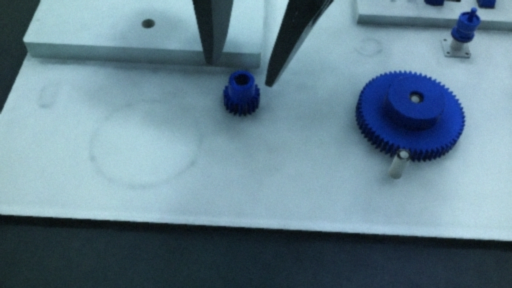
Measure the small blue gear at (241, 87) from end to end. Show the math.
Real size ≈ 2.6 cm
Endpoints: (241, 71), (241, 115)
Apparent size = 115 - 71 = 44 px
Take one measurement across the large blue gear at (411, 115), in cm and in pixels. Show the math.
Real size ≈ 6.2 cm
Endpoints: (357, 103), (463, 128)
Apparent size = sqrt((463 - 357)^2 + (128 - 103)^2) = 109 px
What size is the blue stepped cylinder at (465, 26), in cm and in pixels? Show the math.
Real size ≈ 2.3 cm
Endpoints: (458, 41), (475, 8)
Apparent size = sqrt((475 - 458)^2 + (41 - 8)^2) = 37 px
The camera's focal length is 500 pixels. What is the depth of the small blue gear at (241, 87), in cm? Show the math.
Depth = focal length * real size / apparent size = 500 * 2.6 / 44 = 29.5 cm
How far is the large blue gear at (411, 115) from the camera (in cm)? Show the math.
Depth = focal length * real size / apparent size = 500 * 6.2 / 109 = 28.4 cm
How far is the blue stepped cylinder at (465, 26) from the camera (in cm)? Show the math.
Depth = focal length * real size / apparent size = 500 * 2.3 / 37 = 31.1 cm
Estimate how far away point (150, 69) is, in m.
0.318
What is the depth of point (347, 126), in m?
0.295
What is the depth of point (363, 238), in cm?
26.0
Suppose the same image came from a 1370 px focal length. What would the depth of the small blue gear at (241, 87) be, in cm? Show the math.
Depth = focal length * real size / apparent size = 1370 * 2.6 / 44 = 81.0 cm
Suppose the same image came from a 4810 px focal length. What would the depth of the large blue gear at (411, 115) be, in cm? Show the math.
Depth = focal length * real size / apparent size = 4810 * 6.2 / 109 = 273.6 cm
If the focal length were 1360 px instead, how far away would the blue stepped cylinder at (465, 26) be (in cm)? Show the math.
Depth = focal length * real size / apparent size = 1360 * 2.3 / 37 = 84.5 cm
